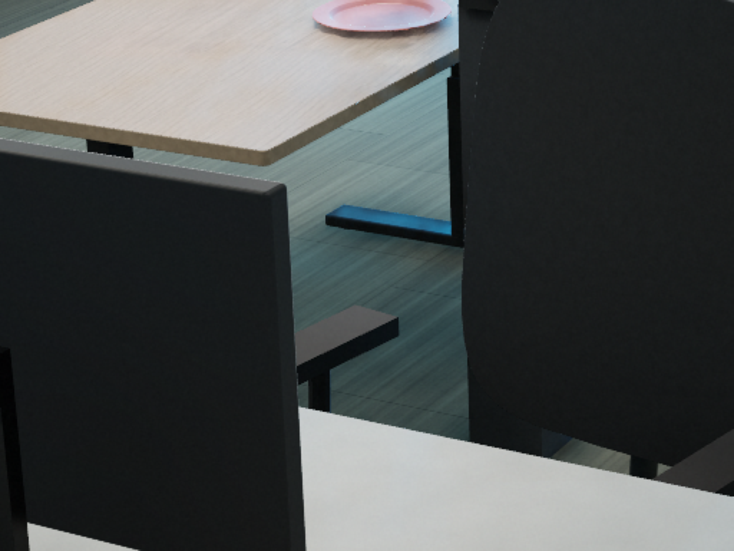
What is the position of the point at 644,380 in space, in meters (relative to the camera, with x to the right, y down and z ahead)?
(0.328, 0.124, 2.980)

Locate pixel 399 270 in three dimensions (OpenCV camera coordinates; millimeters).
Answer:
(66, -10, 5193)

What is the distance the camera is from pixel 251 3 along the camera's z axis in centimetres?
459.6

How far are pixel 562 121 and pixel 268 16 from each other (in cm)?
158.5

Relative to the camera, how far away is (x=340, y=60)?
4224 mm

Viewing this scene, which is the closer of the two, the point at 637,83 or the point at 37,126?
the point at 637,83

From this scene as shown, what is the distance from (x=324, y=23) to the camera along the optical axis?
14.410 feet

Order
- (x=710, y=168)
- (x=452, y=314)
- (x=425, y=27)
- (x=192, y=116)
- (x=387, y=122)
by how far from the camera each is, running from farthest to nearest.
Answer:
1. (x=387, y=122)
2. (x=452, y=314)
3. (x=425, y=27)
4. (x=192, y=116)
5. (x=710, y=168)

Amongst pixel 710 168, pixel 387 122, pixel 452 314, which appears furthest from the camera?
pixel 387 122

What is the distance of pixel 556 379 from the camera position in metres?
3.064

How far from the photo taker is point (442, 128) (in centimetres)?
607.2

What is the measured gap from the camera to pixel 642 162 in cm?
293.6

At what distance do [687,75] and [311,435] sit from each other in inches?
23.97

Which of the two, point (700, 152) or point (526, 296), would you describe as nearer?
point (700, 152)

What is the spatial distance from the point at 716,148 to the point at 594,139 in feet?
0.554

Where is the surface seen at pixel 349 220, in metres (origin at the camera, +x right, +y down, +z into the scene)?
(-0.038, -0.118, 5.400)

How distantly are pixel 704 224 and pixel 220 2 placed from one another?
6.214 feet

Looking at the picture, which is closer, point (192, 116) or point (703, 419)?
point (703, 419)

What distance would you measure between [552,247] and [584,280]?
58mm

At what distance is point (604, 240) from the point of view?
9.803 ft

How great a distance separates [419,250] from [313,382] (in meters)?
2.258

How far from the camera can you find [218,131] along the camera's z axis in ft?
12.760

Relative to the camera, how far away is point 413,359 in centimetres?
475.3
